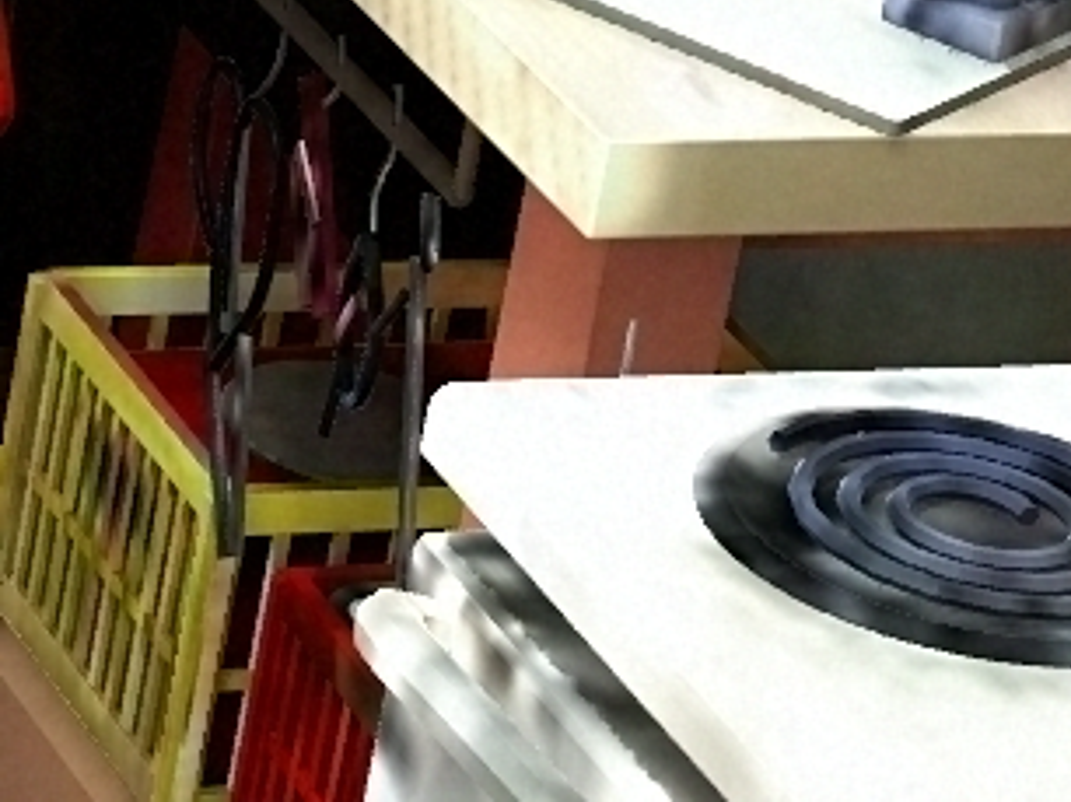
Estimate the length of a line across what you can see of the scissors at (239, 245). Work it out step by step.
Physical size ≈ 21.3 cm
Opposite edges: (239, 70), (239, 555)
Size in the image = 555 − 70 = 485 px
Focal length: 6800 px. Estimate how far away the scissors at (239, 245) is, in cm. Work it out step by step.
Depth = focal length × physical size / size in the image = 6800 × 21.3 / 485 = 298.6 cm
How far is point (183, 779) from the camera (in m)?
3.128
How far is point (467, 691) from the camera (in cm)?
224.4
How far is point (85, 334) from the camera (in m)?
3.219
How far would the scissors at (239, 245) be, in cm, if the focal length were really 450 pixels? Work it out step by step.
Depth = focal length × physical size / size in the image = 450 × 21.3 / 485 = 19.8 cm
